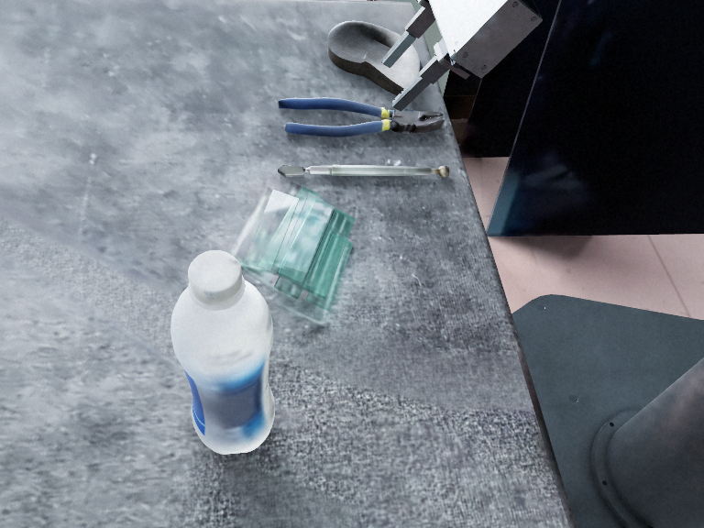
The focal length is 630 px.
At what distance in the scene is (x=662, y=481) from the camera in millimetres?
760

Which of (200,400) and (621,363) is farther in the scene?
(621,363)

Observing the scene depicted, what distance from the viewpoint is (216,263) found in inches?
13.06

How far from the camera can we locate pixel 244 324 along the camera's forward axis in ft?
1.146

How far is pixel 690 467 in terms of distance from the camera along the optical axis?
71.1cm

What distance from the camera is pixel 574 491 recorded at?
852 mm

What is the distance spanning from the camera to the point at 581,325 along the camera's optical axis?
101.5cm

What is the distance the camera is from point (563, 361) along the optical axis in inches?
38.26

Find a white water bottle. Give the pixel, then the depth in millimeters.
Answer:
(228,368), 359 millimeters

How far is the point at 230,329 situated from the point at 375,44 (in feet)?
1.860

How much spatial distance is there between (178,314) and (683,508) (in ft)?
2.275

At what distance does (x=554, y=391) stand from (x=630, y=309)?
225mm

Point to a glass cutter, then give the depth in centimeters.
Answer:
(315, 170), 66.7 centimeters

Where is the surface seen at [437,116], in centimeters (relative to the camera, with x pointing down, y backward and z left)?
(-17.1, -73.3, -10.0)

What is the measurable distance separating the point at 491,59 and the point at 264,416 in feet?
1.221

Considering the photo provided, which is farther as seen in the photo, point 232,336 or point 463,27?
point 463,27

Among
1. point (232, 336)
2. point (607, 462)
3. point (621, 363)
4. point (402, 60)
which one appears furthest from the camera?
point (621, 363)

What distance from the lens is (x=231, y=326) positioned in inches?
13.59

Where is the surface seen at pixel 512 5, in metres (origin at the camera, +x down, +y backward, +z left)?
(-0.218, -0.531, -0.136)

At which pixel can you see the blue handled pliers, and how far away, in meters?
[411, 121], 0.723 meters

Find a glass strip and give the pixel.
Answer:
[316, 218]
